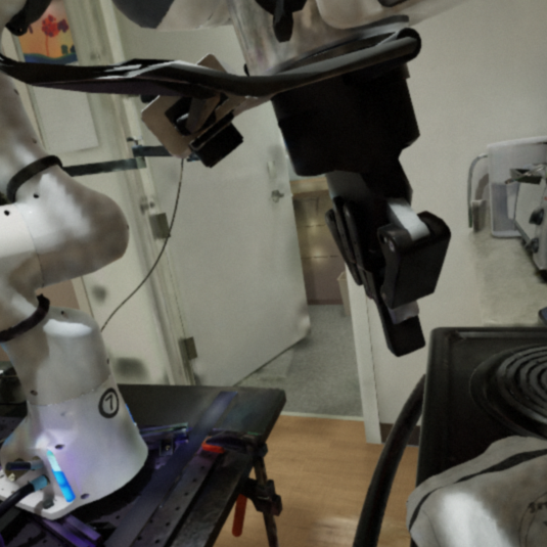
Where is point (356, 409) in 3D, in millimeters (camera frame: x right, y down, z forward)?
(389, 638, 2115)

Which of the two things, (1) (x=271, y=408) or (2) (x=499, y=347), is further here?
(1) (x=271, y=408)

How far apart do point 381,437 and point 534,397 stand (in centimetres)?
146.7

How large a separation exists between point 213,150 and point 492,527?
0.918 feet

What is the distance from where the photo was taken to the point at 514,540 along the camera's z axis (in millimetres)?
282

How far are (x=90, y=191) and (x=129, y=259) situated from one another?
1497 millimetres

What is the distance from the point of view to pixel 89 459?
0.589 meters

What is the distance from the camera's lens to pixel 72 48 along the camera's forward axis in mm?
1791

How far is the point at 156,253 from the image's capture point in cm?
204.5

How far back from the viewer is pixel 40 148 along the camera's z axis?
0.560m

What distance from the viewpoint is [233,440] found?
0.680m

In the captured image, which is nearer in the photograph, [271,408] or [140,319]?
[271,408]

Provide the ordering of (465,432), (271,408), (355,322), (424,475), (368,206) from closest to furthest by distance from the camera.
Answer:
(368,206), (424,475), (465,432), (271,408), (355,322)

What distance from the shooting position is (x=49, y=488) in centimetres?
60.2

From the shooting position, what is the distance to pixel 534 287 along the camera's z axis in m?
0.930

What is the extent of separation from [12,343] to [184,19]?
1.433 ft

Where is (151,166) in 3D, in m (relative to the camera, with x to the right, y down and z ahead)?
(-0.544, -0.480, 2.025)
